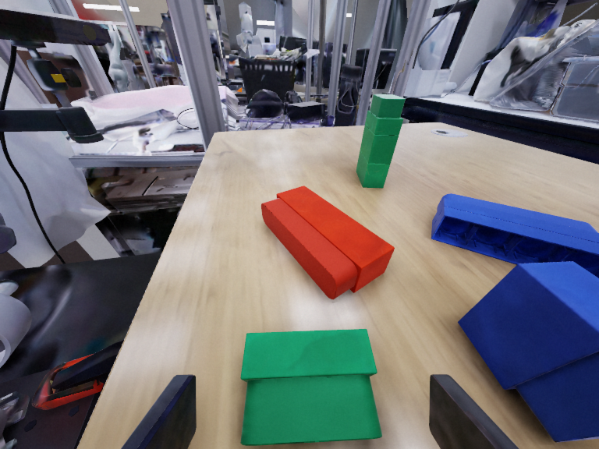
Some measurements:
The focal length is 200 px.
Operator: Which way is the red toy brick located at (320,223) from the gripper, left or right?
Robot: Going by the photo, right.
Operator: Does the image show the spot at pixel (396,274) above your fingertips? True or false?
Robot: True.
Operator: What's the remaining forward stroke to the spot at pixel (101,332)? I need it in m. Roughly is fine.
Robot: Around 0.12 m forward.
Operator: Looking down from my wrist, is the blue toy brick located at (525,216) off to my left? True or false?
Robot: false
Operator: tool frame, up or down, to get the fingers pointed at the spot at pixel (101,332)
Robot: The gripper should go down.
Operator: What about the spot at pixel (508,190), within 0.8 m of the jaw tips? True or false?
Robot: true
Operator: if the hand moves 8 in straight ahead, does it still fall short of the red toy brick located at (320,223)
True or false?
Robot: false
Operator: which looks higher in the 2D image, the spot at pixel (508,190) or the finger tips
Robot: The spot at pixel (508,190) is higher in the 2D image.
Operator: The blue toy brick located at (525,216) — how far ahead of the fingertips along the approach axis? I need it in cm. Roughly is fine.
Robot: 11 cm in the pointing direction.
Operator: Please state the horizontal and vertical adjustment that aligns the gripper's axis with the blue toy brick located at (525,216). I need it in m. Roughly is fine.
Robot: Move 0.22 m right and 0.07 m up.
